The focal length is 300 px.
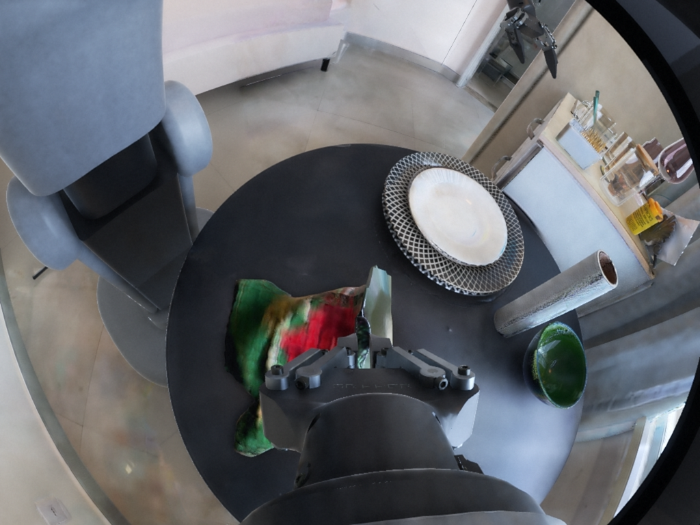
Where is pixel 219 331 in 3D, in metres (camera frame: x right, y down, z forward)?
(-0.154, 0.081, 0.329)

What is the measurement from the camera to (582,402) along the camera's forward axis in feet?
1.349

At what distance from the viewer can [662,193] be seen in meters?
0.527

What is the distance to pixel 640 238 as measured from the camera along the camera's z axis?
16.16 inches

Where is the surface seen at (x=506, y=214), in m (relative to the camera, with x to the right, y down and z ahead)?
(0.290, -0.090, 0.512)

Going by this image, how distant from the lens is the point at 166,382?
70.7cm

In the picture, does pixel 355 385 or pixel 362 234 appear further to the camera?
pixel 362 234

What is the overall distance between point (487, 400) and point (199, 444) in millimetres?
376

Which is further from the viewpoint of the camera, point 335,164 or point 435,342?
point 335,164

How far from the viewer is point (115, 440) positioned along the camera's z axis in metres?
0.734

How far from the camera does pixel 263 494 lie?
25.9cm

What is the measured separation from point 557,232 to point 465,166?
0.238m

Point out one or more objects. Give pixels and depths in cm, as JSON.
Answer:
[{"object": "grey cylinder", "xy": [525, 308], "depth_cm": 36.9}, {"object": "green bowl", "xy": [546, 357], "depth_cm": 41.7}, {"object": "glass jar", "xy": [622, 180], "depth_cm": 38.4}, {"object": "white small plate", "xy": [463, 236], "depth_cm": 46.3}]

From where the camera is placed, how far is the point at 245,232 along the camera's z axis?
393 mm

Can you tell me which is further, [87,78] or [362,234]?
[362,234]

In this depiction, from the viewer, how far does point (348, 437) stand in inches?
2.67

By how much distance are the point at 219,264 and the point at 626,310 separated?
0.785m

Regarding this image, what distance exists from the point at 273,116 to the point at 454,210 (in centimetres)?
147.0
